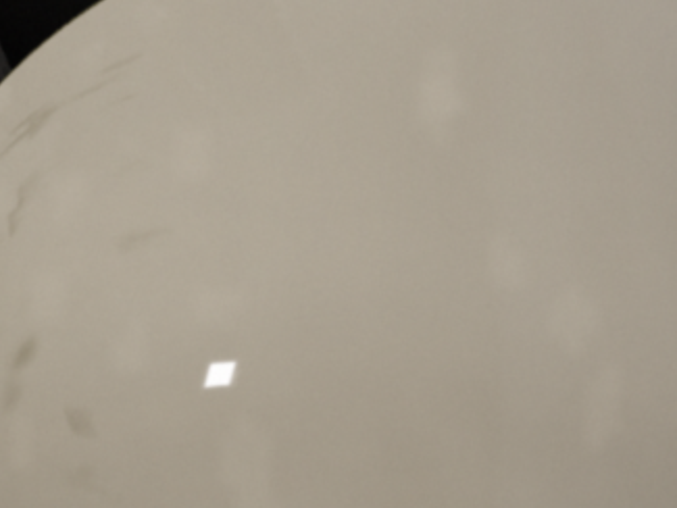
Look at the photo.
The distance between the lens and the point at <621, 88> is 13.2 cm.
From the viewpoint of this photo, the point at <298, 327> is 11.4 cm away.
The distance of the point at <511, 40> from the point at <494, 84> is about 0.8 cm.
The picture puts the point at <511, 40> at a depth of 13.4 cm.
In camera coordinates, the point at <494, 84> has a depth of 12.9 cm.
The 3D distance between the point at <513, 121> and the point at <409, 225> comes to 1.5 cm.
